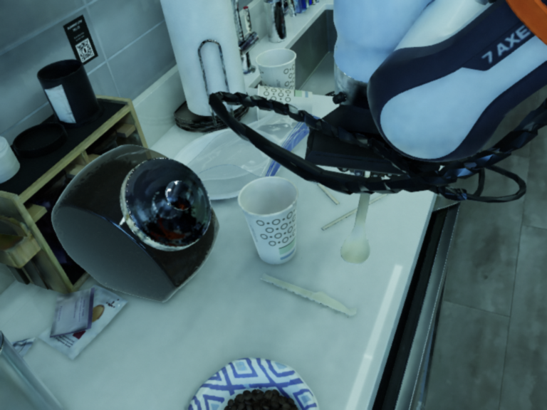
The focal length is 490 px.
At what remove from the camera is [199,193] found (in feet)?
2.29

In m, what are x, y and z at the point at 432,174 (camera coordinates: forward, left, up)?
(0.322, -0.104, 0.020)

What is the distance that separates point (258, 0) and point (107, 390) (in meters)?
1.12

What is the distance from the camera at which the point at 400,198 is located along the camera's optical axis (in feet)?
2.77

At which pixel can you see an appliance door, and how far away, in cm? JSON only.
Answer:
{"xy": [424, 322], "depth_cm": 71.5}

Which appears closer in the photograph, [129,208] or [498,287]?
[129,208]

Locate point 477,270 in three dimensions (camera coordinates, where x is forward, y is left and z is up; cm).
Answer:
(178.3, -73.8, -23.6)

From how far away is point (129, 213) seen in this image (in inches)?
24.41

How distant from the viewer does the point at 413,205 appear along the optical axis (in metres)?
0.83

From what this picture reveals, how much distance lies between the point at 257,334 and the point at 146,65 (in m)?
0.64

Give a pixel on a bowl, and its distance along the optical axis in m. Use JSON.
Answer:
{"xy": [242, 371], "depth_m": 0.599}

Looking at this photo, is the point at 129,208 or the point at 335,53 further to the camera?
the point at 129,208

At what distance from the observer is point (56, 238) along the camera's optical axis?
755 mm

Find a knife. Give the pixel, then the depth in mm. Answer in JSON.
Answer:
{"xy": [329, 300], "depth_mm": 697}

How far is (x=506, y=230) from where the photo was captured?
6.258ft

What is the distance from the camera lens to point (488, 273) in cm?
176.5

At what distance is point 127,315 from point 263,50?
0.90 m

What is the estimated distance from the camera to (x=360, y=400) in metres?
0.58

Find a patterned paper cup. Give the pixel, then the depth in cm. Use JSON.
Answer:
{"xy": [278, 239], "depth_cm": 72.3}

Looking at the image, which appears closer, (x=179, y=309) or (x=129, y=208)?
(x=129, y=208)

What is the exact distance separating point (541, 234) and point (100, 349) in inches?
68.15

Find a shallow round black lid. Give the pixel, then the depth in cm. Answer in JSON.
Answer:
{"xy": [34, 146], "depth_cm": 72.6}

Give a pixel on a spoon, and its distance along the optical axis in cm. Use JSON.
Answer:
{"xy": [353, 254], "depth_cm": 62.8}
